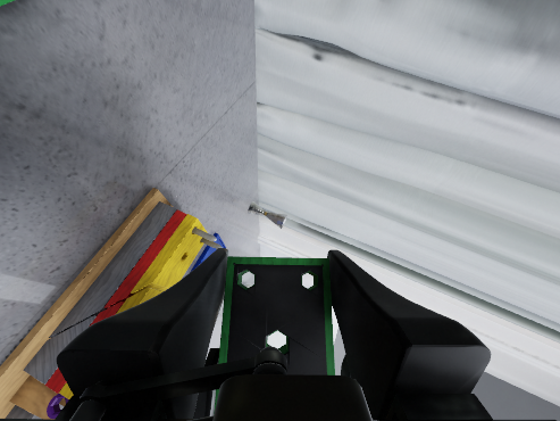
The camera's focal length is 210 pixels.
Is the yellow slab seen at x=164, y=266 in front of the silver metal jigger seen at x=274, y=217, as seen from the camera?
Yes
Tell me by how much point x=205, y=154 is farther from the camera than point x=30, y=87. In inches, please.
Around 7.7 inches
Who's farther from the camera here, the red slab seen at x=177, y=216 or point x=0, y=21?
The red slab seen at x=177, y=216
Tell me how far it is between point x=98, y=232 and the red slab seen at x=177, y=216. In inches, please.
Around 2.8 inches
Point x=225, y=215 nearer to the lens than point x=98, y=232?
No
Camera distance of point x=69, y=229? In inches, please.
Around 7.1 inches
